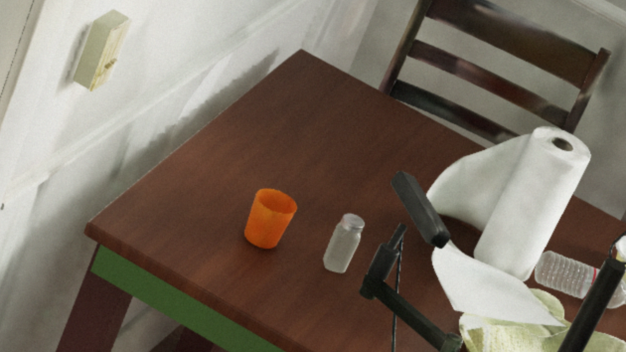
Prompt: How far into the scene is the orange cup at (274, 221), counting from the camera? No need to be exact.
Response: 4.5 m

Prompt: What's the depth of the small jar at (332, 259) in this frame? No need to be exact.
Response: 4.5 m

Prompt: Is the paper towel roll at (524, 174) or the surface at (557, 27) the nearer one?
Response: The paper towel roll at (524, 174)

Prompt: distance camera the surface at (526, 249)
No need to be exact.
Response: 4.7 m

